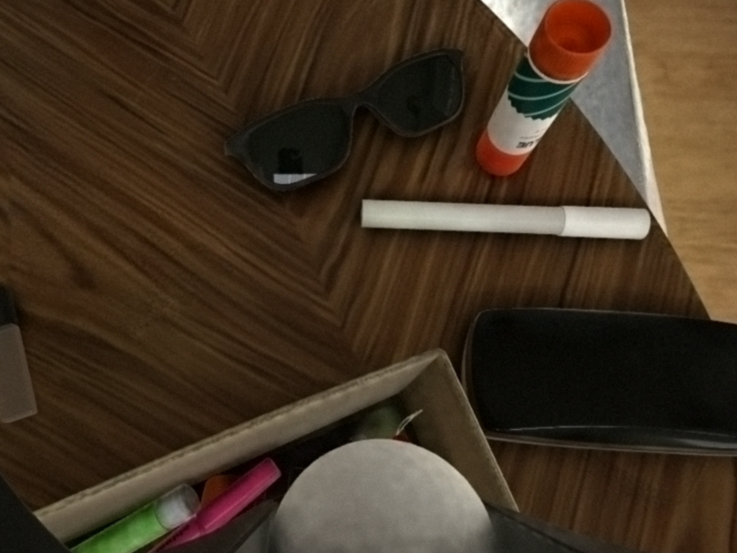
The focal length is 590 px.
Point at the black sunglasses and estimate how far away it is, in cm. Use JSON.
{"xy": [428, 99], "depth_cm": 31.7}
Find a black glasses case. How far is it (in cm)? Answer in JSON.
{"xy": [550, 385], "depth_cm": 26.4}
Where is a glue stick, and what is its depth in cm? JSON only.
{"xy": [516, 126], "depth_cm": 27.6}
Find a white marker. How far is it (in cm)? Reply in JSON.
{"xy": [454, 215], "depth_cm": 30.2}
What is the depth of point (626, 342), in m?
0.273
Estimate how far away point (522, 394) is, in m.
0.264
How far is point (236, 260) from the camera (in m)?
0.307
